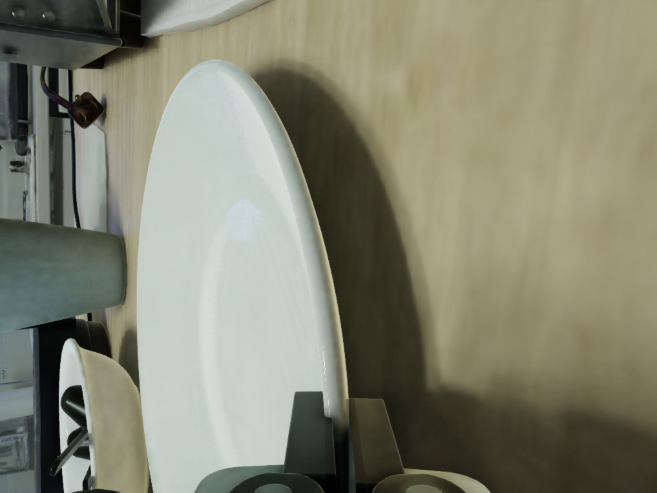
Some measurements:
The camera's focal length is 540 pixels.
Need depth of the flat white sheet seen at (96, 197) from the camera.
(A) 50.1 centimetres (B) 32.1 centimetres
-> A
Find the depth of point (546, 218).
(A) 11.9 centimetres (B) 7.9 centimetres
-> B
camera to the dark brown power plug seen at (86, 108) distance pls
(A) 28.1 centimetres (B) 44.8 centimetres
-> B
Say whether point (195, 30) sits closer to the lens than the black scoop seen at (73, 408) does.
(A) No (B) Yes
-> B
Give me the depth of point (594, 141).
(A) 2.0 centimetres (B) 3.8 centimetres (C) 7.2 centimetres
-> C
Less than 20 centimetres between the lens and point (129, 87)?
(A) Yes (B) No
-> B
